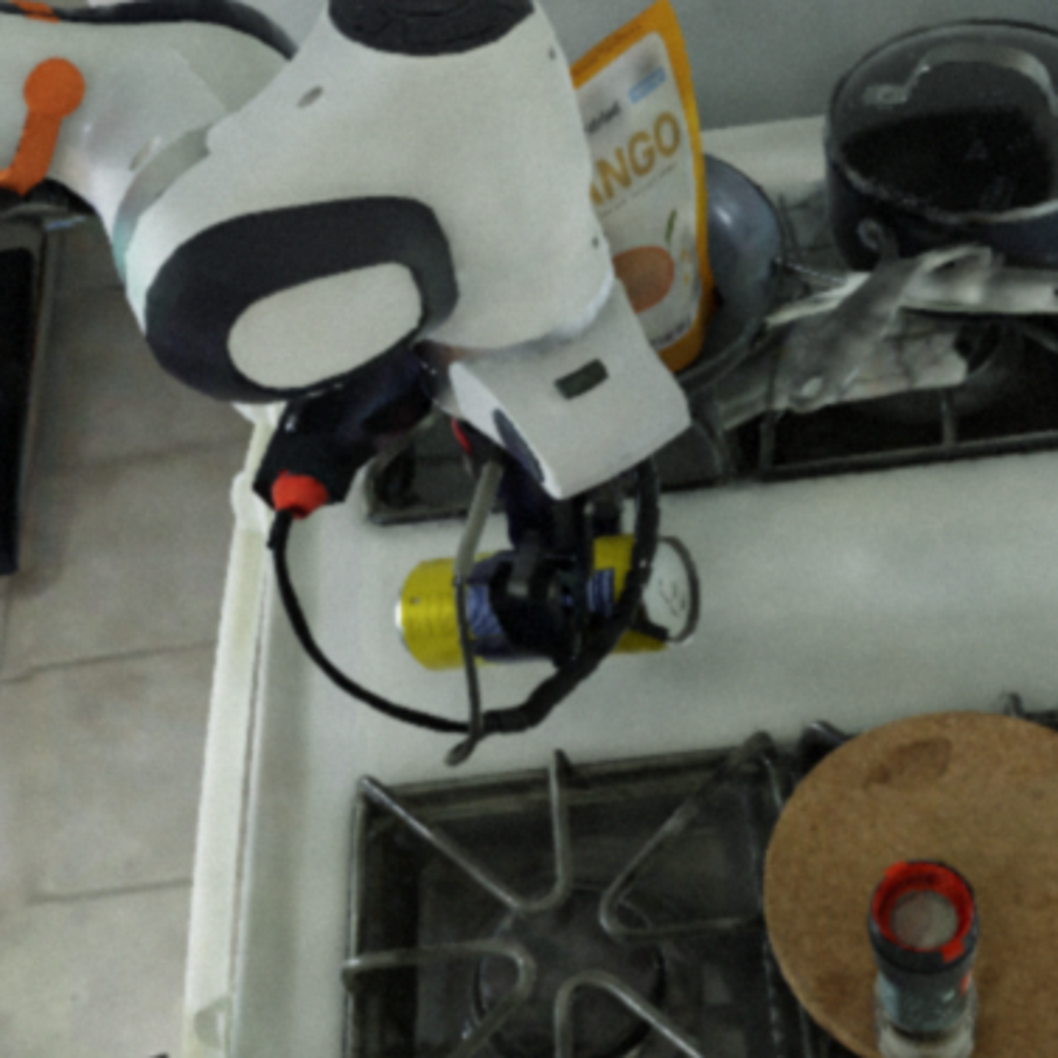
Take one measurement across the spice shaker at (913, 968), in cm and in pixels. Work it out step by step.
True span ≈ 3.4 cm
Edge pixels: (879, 968), (970, 968)
Span in the image = 970 - 879 = 91 px
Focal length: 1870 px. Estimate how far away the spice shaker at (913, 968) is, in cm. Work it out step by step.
Distance from the camera = focal length × true span / span in the image = 1870 × 3.4 / 91 = 69.9 cm
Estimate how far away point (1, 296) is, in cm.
252.1
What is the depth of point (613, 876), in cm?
92.8
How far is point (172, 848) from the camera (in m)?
2.00
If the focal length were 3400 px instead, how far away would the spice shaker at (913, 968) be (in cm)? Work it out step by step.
Distance from the camera = focal length × true span / span in the image = 3400 × 3.4 / 91 = 127.0 cm
